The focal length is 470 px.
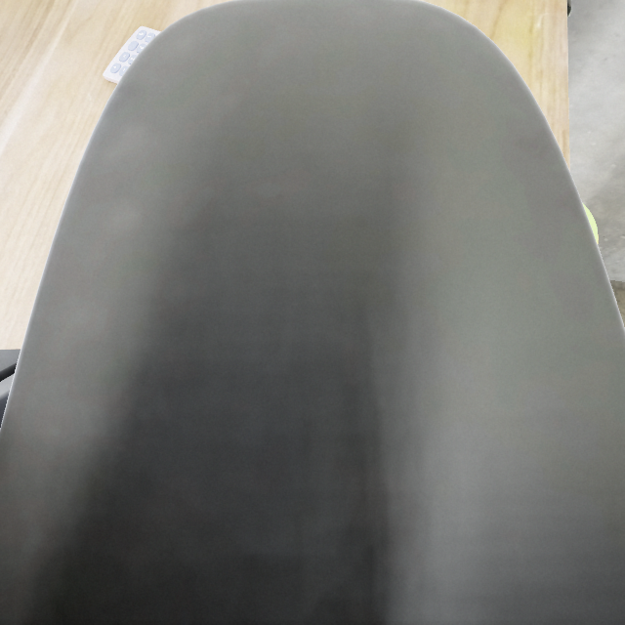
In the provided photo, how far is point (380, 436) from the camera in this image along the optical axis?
4.0 centimetres

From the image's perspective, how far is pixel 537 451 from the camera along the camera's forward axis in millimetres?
40

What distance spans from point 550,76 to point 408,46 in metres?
0.343

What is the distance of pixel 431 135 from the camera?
5.5cm

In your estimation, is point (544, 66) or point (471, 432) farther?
point (544, 66)

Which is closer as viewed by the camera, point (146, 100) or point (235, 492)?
point (235, 492)

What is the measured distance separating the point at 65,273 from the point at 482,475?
0.047m

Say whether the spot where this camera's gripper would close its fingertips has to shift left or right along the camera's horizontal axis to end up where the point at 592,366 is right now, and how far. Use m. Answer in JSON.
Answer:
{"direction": "right", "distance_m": 0.024}

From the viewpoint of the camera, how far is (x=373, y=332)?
4.4cm

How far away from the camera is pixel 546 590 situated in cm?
3.6

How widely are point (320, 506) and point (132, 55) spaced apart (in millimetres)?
397

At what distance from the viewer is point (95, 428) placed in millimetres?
43

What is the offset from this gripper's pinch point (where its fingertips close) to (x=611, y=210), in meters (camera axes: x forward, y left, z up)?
(0.898, -0.611, 0.226)

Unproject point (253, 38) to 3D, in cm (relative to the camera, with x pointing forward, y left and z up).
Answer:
(6.7, 0.8, 3.9)

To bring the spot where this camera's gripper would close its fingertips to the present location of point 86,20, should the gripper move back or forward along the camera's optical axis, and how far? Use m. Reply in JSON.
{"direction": "forward", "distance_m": 0.313}

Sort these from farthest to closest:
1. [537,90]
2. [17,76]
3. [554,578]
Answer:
[17,76]
[537,90]
[554,578]

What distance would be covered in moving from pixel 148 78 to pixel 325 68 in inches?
1.00

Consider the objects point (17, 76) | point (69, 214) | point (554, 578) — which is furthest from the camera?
point (17, 76)

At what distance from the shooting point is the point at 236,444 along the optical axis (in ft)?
0.133

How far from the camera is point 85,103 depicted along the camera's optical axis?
34.6 cm

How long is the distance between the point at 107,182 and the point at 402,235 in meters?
0.036

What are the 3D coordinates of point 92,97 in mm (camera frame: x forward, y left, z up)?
(348, 163, 159)

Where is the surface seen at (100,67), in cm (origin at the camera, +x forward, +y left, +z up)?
(35.8, 16.2, 18.6)

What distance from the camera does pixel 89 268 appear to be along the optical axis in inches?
2.03

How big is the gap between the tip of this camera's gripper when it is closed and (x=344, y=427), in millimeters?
25

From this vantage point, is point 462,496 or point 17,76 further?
point 17,76
